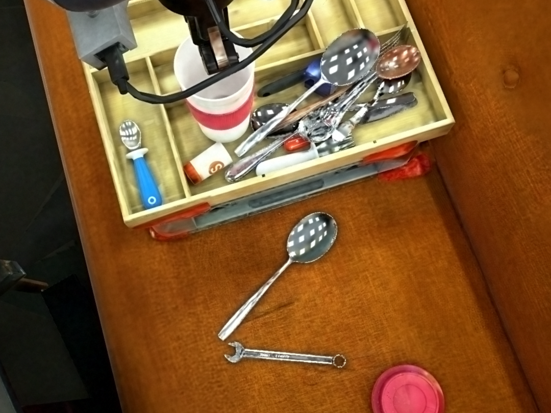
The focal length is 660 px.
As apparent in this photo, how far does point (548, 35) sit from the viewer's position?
0.75 m

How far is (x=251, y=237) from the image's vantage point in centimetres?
96.8

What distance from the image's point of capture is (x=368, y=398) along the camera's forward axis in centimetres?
90.8

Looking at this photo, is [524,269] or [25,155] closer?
[524,269]

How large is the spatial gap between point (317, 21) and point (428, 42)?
16.0 centimetres

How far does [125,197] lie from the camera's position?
2.734 feet

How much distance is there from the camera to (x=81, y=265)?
1417mm

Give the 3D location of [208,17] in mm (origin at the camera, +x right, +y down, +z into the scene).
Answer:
(-53, -151, 520)

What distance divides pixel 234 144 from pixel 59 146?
0.38 m

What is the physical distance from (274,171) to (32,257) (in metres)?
0.81

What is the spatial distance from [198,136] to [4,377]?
39.2cm

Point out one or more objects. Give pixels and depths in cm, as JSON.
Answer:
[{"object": "copper-coloured spoon", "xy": [389, 66], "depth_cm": 88.4}, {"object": "white cylindrical container", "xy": [211, 155], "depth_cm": 84.3}, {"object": "wrench", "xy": [255, 354], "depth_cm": 92.0}, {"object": "metal utensil", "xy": [342, 63], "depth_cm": 85.1}]

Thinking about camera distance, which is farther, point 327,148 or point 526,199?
point 327,148

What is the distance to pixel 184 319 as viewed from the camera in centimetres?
94.2

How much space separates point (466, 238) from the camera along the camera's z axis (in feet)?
3.21

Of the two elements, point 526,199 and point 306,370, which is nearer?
point 526,199

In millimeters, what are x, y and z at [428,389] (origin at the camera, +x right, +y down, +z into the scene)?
(204, 244, 884)

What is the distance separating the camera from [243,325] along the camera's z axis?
93.6cm
